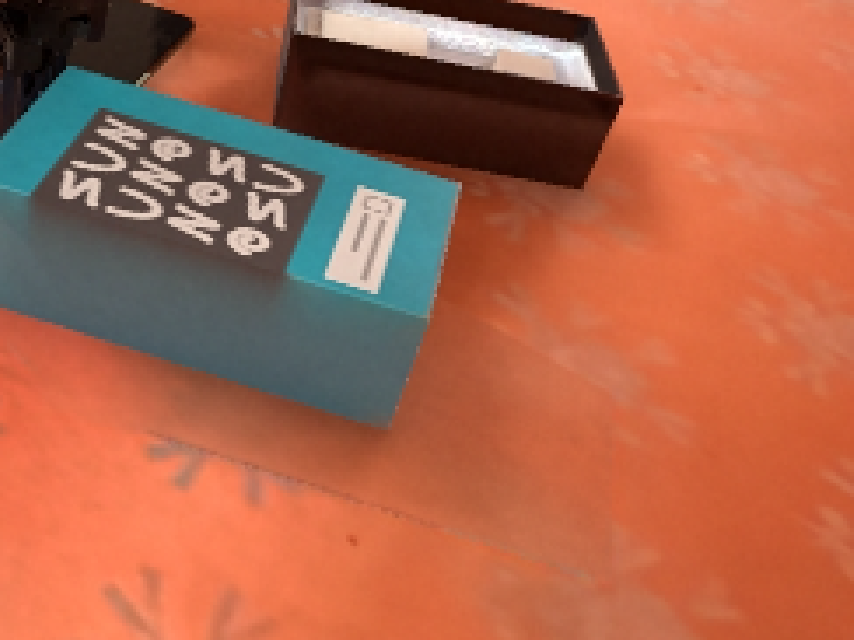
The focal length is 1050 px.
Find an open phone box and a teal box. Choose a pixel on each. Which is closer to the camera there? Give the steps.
Open phone box: at (428, 96), depth ≈ 56.4 cm
Teal box: at (134, 218), depth ≈ 40.3 cm
Comparison: 40.3 < 56.4
Answer: teal box
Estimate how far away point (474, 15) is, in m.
0.629
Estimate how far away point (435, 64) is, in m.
0.551
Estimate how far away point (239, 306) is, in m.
0.410
